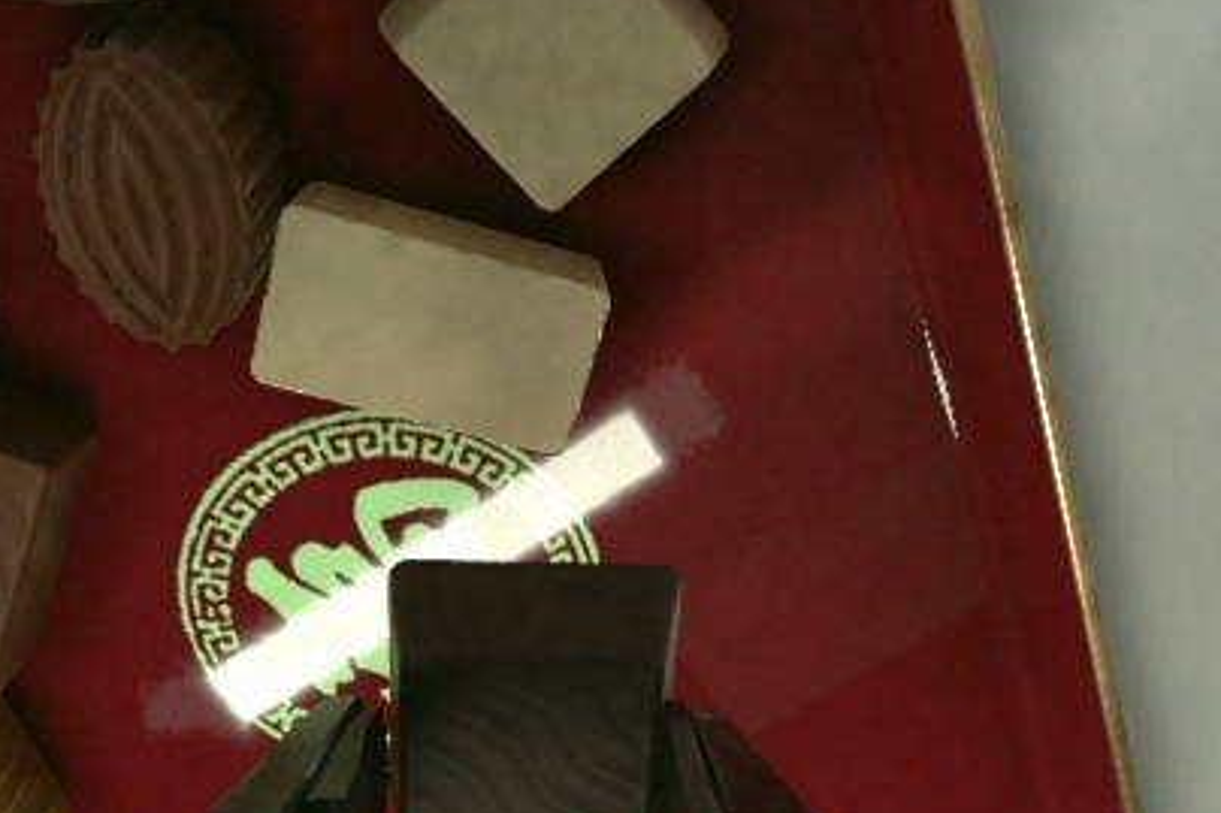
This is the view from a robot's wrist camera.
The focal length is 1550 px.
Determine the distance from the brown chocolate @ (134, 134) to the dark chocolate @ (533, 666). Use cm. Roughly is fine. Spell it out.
Seven centimetres
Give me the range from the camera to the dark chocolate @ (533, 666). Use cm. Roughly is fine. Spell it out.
Fourteen centimetres
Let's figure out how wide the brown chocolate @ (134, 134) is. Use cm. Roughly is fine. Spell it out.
Three centimetres
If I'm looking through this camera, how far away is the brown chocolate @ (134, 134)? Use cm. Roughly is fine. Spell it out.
Sixteen centimetres
